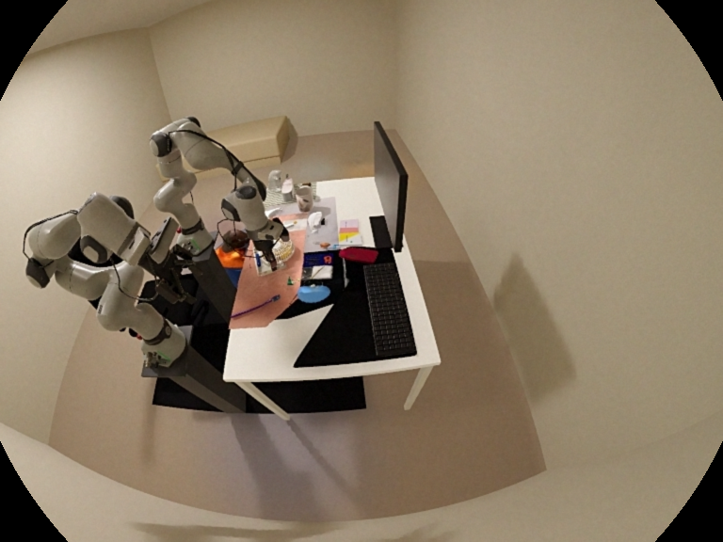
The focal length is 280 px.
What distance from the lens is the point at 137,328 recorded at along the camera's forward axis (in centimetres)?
68.4

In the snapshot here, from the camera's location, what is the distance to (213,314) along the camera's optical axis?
1885mm

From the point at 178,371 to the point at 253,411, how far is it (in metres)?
0.748

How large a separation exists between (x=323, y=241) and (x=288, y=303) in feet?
1.218

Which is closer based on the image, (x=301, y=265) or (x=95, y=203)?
(x=95, y=203)

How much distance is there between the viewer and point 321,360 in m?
0.885

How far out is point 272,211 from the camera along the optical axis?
56.45 inches

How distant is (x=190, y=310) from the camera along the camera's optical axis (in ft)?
4.678

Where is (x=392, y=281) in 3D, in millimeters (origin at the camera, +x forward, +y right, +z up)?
(1075, 120, -42)

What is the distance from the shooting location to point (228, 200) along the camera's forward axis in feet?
2.701

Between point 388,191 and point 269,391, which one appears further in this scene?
point 269,391

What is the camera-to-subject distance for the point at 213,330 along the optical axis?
170.8 cm

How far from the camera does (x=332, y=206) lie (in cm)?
147.0

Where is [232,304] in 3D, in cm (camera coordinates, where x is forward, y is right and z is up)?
(157.8, -80.6, -20.8)

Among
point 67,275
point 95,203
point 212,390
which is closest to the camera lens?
point 95,203

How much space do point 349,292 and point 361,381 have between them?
2.450ft

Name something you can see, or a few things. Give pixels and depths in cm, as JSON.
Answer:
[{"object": "keyboard", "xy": [395, 322], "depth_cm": 96.0}, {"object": "black desk mat", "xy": [333, 340], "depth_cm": 93.7}, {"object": "grey desk mat", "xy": [329, 210], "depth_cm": 144.7}, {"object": "dark red case", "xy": [348, 253], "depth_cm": 120.0}, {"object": "pink towel", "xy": [259, 294], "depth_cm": 108.0}, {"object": "monitor", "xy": [384, 164], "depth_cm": 102.2}]

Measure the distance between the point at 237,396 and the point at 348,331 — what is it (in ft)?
3.018
